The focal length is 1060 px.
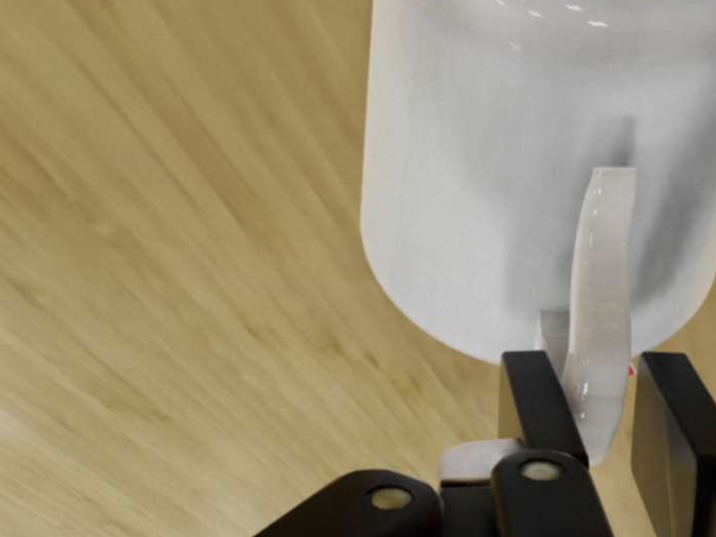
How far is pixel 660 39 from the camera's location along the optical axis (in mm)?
135

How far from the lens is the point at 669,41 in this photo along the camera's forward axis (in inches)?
5.33

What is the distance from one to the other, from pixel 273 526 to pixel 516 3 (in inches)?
2.81

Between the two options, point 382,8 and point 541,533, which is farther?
point 382,8

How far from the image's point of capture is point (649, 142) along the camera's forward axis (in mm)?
150

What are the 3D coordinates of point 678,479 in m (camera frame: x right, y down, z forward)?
(0.043, 0.028, 0.142)

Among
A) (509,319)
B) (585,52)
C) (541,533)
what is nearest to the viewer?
(541,533)

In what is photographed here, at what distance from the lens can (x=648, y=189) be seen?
6.23 inches

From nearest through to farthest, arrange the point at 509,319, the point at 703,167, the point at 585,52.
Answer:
the point at 585,52 → the point at 703,167 → the point at 509,319

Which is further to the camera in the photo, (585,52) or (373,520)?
(585,52)

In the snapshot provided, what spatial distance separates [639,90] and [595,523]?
2.37 inches

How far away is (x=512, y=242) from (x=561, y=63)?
37mm

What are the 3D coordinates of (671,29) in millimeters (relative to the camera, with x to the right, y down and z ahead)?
(40, -30, 134)

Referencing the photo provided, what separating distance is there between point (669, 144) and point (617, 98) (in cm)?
1.3

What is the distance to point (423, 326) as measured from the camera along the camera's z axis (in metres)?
0.199

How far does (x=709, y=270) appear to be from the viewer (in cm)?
19.1

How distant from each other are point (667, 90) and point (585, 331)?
0.035 meters

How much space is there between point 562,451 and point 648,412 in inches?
1.21

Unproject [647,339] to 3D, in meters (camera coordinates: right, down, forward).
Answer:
(0.053, 0.013, 0.193)

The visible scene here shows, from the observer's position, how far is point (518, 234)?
168mm

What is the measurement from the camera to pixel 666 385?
153mm

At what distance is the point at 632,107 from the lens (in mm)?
145

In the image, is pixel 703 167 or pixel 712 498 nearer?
pixel 712 498
